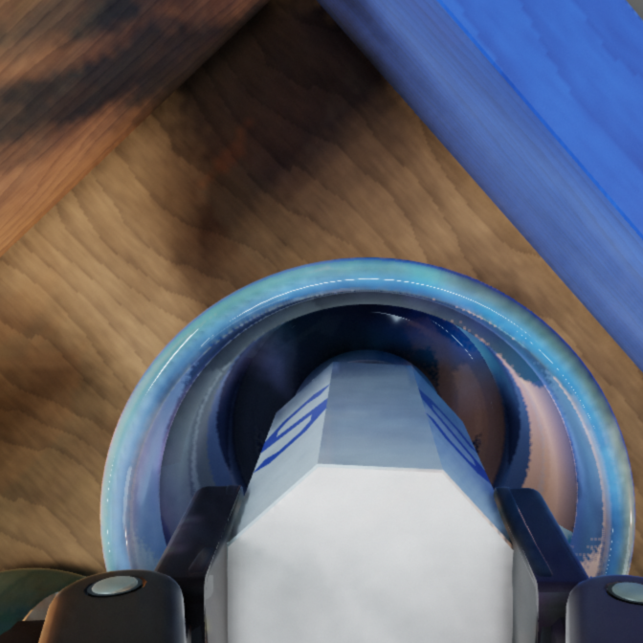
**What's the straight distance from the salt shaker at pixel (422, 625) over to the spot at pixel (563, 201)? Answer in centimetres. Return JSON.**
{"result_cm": 5.6}

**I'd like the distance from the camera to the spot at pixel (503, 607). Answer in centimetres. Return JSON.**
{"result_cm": 11.1}

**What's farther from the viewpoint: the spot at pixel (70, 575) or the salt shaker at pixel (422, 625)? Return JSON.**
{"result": "spot at pixel (70, 575)"}

